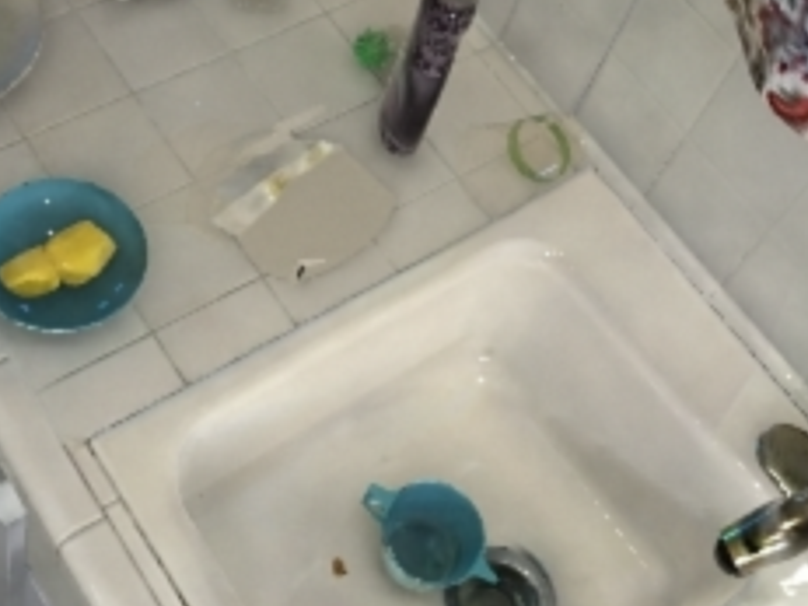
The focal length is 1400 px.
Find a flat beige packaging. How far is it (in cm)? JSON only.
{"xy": [302, 218], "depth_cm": 126.2}
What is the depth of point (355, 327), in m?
1.211
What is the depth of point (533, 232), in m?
1.298
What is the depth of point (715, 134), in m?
1.218
